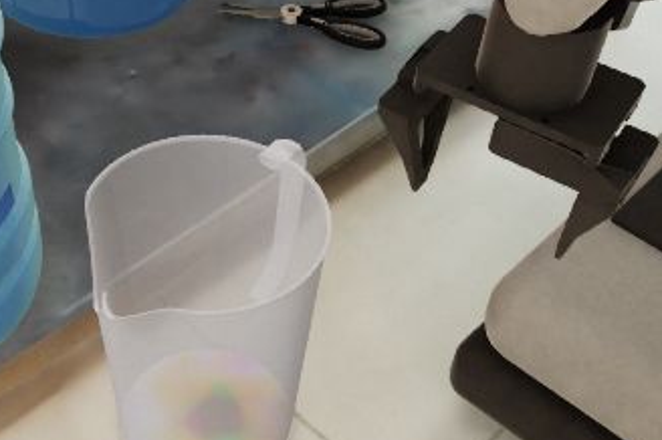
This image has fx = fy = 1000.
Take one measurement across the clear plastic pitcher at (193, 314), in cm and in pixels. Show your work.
Physical size ≈ 16.3 cm
Edge pixels: (99, 324), (314, 303)
Size in the image = sqrt((314 - 99)^2 + (324 - 303)^2) = 216 px
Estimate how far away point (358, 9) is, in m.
1.20
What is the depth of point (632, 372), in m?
0.77
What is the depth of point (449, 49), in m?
0.52
